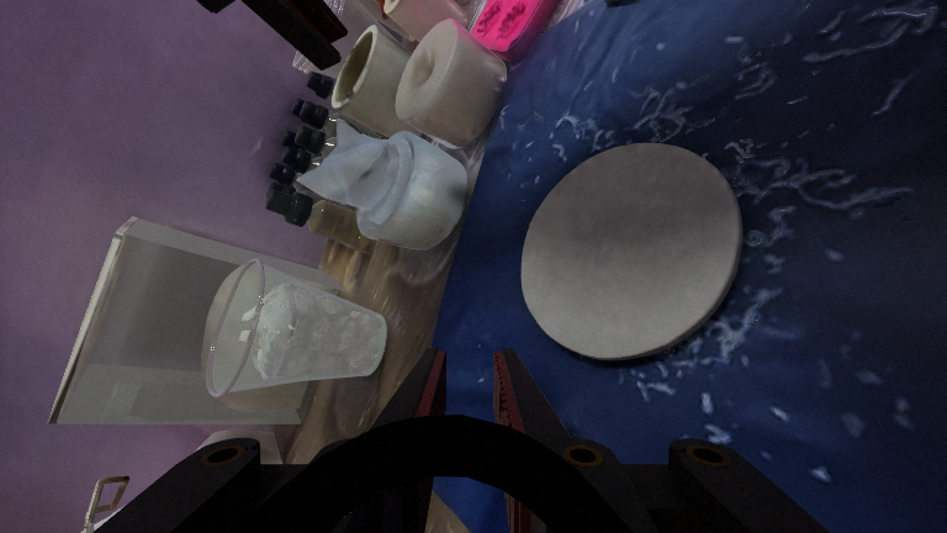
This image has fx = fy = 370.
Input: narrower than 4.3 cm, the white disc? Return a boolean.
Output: False
